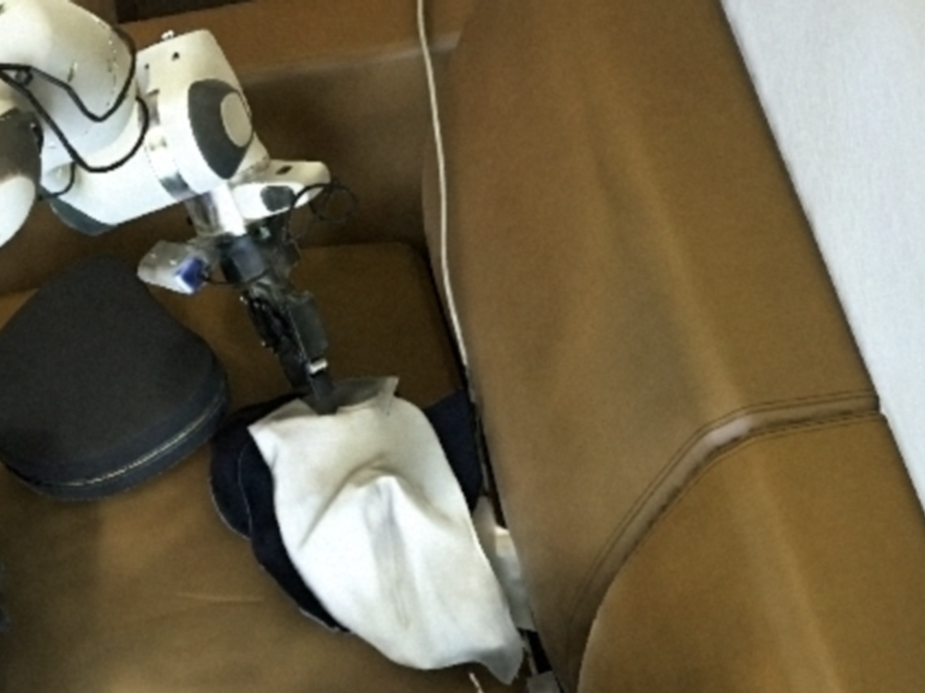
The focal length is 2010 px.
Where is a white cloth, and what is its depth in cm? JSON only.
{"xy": [355, 477], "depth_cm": 186.1}
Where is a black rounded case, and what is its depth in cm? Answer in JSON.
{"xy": [60, 412], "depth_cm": 193.6}
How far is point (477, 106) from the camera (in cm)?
188.2
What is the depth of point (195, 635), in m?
1.894
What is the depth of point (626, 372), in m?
1.631
